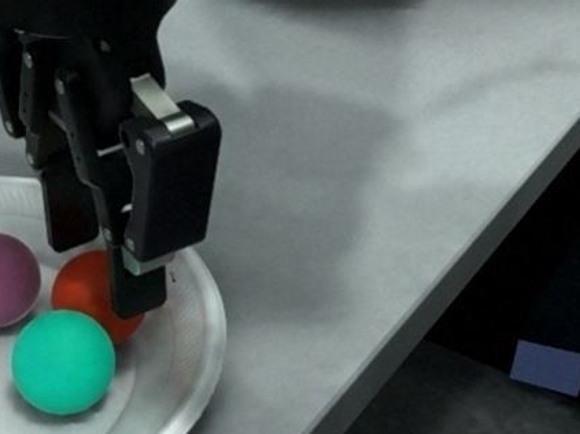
Q: What's the distance to point column 192, row 215 from the camera position? (Unit: cm)
A: Approximately 43.6 cm
Q: is point column 23, row 210 nearer to camera compared to point column 91, row 364
Write 1 for yes and 0 for no.
A: 0
Q: Along the viewing direction, how far away is the green ball at column 71, row 371? (Unit: cm)
A: Approximately 46.3 cm
Q: Depth to point column 106, row 201, please. (Unit: cm)
A: Approximately 44.8 cm
Q: Length of the straight line joining the green ball at column 71, row 371 and point column 109, row 378? (Unit: cm)
A: Approximately 1.9 cm
Q: please estimate depth for point column 109, row 378
(Unit: cm)
A: Approximately 47.6 cm
Q: Is point column 93, row 104 at less than 100 cm from the camera? Write 1 for yes and 0 for no.
A: 1
Q: What's the depth to point column 63, row 363? (Unit: cm)
A: Approximately 46.2 cm
